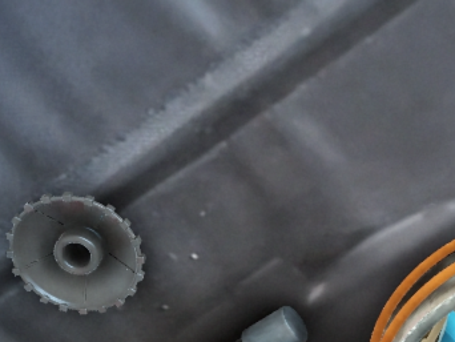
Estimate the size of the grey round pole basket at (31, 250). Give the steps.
True size ≈ 5.2 cm
Edges: (13, 224), (138, 281)
Size in the image = sqrt((138 - 13)^2 + (281 - 224)^2) = 137 px
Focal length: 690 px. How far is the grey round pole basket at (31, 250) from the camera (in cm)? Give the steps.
Distance from the camera = focal length * true size / size in the image = 690 * 5.2 / 137 = 26.2 cm
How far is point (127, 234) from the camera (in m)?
0.267
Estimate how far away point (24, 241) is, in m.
0.271
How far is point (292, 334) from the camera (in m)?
0.282
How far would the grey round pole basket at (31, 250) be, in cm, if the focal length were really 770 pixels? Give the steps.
Distance from the camera = focal length * true size / size in the image = 770 * 5.2 / 137 = 29.2 cm
